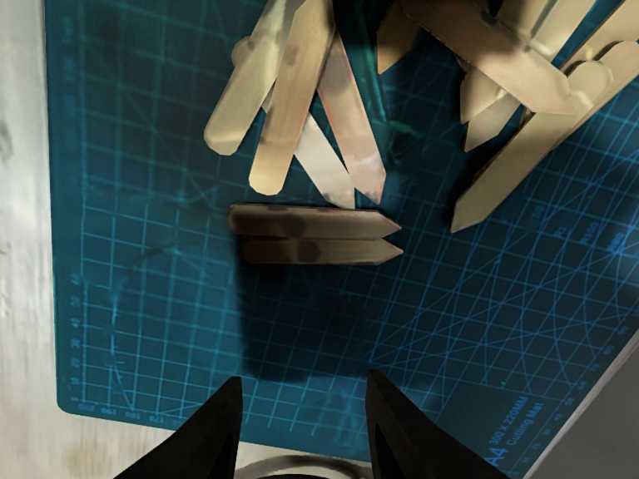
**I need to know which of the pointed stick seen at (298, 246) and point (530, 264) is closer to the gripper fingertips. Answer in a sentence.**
The jaws are nearer to one of the pointed stick seen at (298, 246) and point (530, 264), namely the pointed stick seen at (298, 246).

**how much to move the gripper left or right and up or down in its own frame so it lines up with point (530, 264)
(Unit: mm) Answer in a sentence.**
The alignment correction needed for point (530, 264) in gripper coordinates is 84mm right and 26mm up.

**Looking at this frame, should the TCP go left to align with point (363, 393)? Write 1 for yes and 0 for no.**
0

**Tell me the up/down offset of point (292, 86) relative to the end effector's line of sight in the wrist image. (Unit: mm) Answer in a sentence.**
The up/down move of the end effector in its own frame that lines it up with point (292, 86) is 86mm up.

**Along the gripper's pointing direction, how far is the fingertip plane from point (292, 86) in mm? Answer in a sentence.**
The approach-axis offset between the TCP and point (292, 86) is 23mm.

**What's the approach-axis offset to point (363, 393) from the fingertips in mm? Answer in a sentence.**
The forward offset of point (363, 393) from the gripper's fingertips along the approach axis is 36mm.

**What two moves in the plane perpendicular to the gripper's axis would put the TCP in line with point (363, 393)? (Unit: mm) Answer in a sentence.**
To line the gripper up with point (363, 393) in its own frame, it should move 25mm right and 37mm down.

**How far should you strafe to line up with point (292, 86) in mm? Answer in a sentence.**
Relative to the jaws, the side-to-side position of point (292, 86) is 2mm left.

